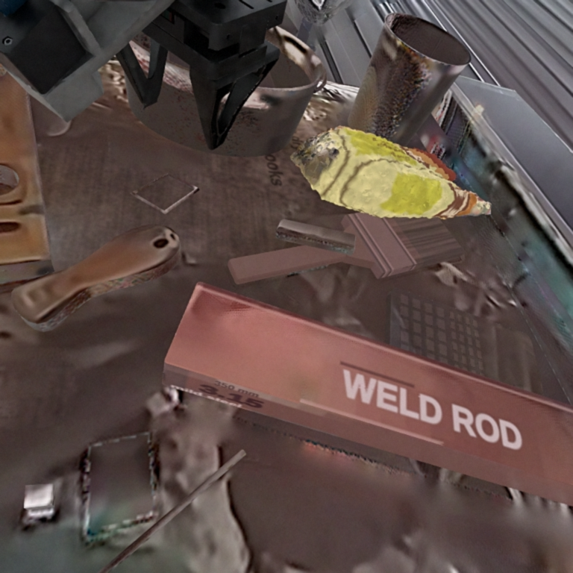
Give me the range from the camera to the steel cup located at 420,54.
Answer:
396 millimeters.
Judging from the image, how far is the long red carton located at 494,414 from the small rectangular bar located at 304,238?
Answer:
199 millimeters.
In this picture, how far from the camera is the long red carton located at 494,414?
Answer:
272 millimeters.
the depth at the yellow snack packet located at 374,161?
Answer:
372 millimeters.
